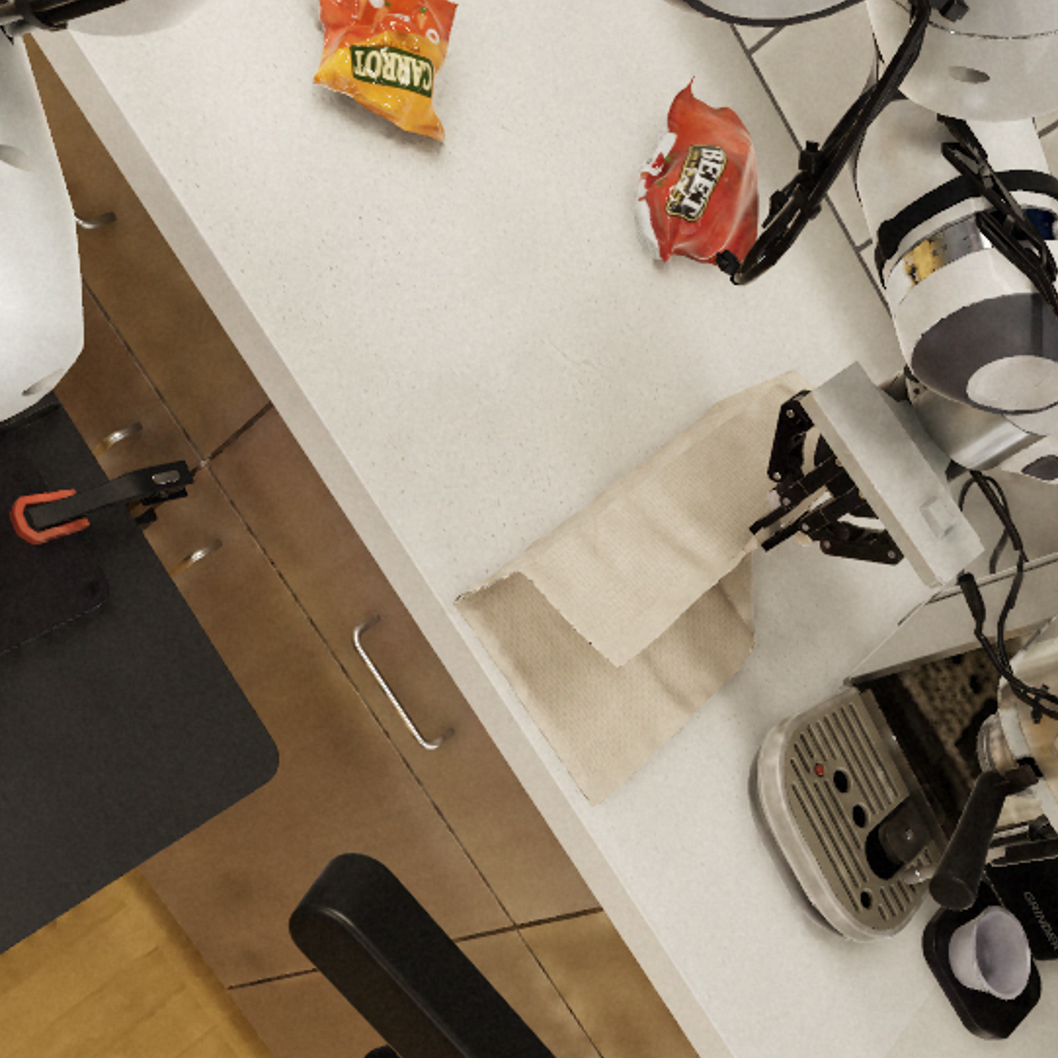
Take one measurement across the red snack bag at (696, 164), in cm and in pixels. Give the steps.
Real span ≈ 12.9 cm
Endpoints: (696, 98), (696, 261)
Span in the image = 261 - 98 = 163 px
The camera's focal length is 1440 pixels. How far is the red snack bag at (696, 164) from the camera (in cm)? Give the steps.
Depth = focal length * real span / span in the image = 1440 * 12.9 / 163 = 114.0 cm
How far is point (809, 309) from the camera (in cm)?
130.1
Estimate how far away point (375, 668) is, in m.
1.057
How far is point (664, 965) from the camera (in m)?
1.034
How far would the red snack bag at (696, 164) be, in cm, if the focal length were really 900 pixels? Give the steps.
Depth = focal length * real span / span in the image = 900 * 12.9 / 163 = 71.2 cm
